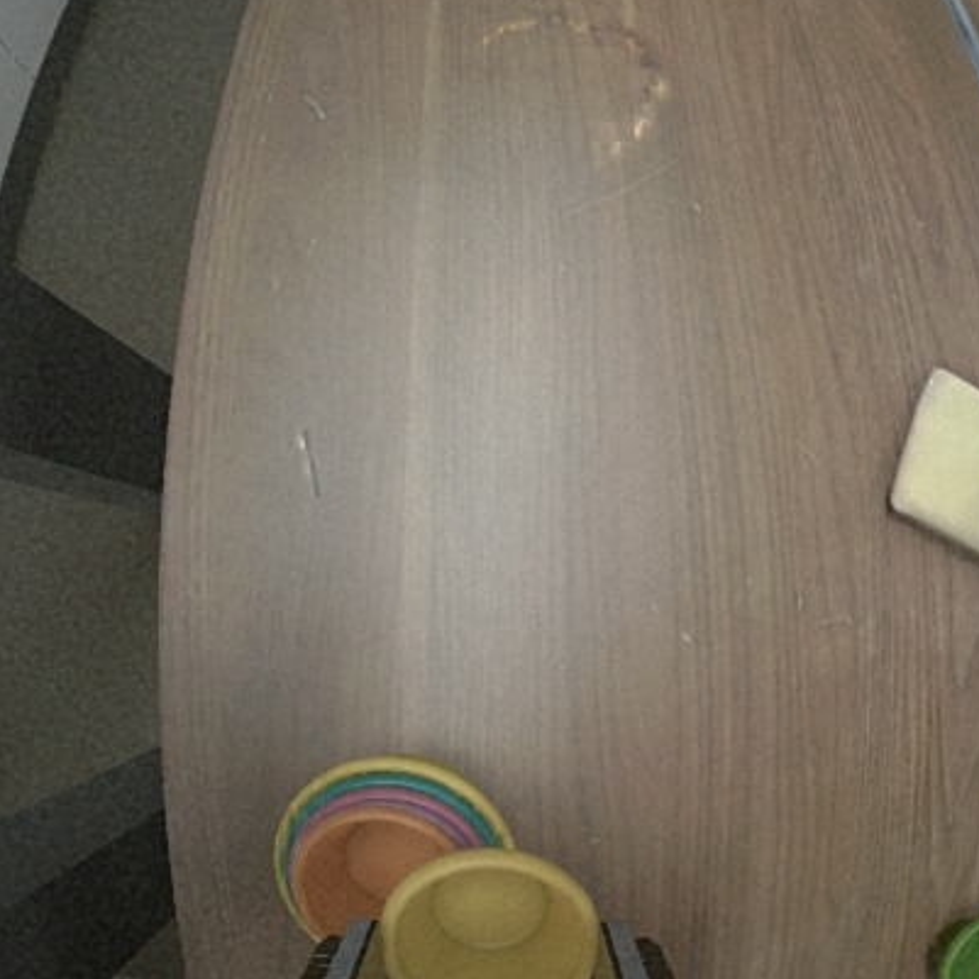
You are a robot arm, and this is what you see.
To line the gripper up with the green stacking cup near 975,963, it should move 24.8 cm right and 12.1 cm down.
From the hand camera's perspective, the teal stacking cup near 487,833 is offset from the gripper centerline by 0.8 cm up.
In its own frame, the gripper should go toward the pink stacking cup near 430,801 by 2.0 cm left and 2.1 cm up.
